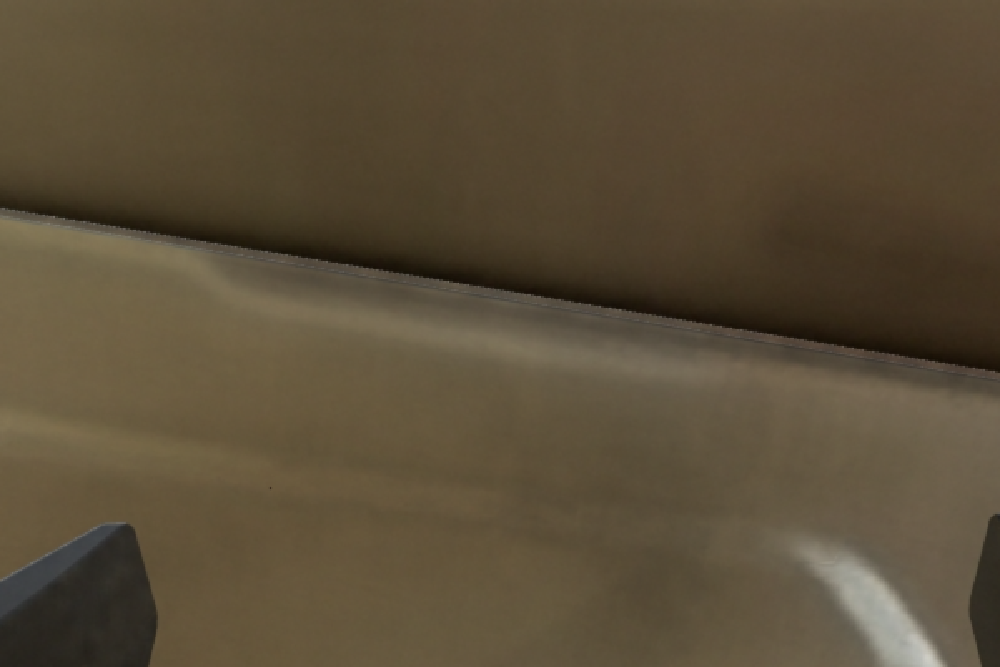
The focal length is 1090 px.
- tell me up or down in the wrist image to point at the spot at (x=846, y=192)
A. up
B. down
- A. up
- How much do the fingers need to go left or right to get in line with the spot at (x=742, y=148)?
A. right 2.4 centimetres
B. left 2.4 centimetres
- A. right 2.4 centimetres
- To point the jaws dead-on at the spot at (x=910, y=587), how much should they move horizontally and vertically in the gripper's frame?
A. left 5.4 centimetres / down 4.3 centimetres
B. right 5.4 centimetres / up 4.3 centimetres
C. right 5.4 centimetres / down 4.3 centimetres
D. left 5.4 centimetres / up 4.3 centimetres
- C. right 5.4 centimetres / down 4.3 centimetres
